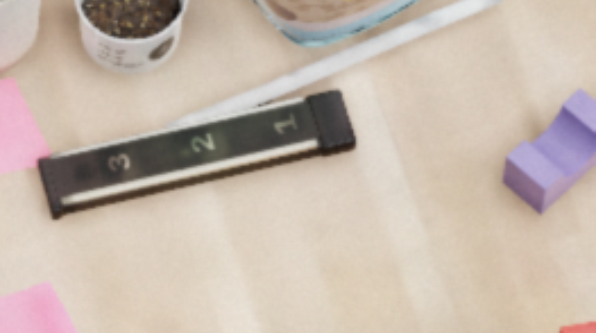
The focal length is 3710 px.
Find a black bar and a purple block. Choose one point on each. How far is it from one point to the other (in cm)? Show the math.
Black bar: at (273, 123), depth ~ 260.8 cm
Purple block: at (572, 152), depth ~ 257.8 cm
Offset across the image ~ 20.5 cm
Depth offset = 260.8 - 257.8 = 3.0 cm
Straight-line distance = sqrt(offset across the image**2 + depth offset**2) = sqrt(20.5**2 + 3.0**2) = 20.7 cm
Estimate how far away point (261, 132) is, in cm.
260.6
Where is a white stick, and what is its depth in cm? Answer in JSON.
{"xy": [334, 60], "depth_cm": 263.0}
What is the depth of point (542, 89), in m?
2.623
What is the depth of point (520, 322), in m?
2.548
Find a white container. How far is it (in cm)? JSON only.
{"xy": [107, 55], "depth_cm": 263.0}
